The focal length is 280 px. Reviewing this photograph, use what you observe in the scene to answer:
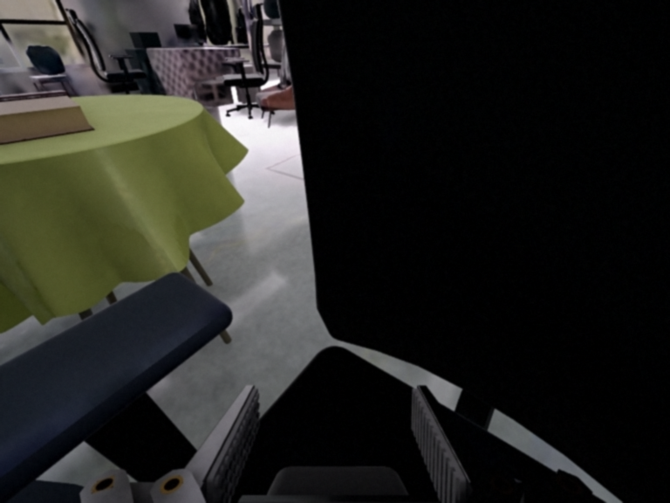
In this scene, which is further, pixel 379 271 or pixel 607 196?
pixel 379 271

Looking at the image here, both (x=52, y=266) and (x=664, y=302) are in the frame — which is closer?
(x=664, y=302)

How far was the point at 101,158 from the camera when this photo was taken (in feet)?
1.444

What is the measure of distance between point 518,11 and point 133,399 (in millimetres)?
342

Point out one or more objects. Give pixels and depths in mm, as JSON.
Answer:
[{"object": "open book-shaped box", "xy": [47, 123], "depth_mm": 471}]

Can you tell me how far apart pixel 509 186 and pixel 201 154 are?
581 millimetres

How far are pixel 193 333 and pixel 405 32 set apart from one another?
0.268 m

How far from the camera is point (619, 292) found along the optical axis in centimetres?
19.0

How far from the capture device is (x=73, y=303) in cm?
47.6

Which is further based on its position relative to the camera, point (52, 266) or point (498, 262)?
point (52, 266)

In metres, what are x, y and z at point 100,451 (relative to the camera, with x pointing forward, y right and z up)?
(0.220, -0.185, -0.158)

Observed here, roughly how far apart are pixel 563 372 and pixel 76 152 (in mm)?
669

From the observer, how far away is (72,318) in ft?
3.504

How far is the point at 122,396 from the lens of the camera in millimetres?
185

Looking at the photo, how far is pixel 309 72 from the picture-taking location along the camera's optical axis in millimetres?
231

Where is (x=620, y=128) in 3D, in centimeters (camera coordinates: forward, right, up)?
(15.6, 16.0, 6.9)

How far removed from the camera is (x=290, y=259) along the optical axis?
1343 mm

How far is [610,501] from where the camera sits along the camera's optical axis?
640 mm
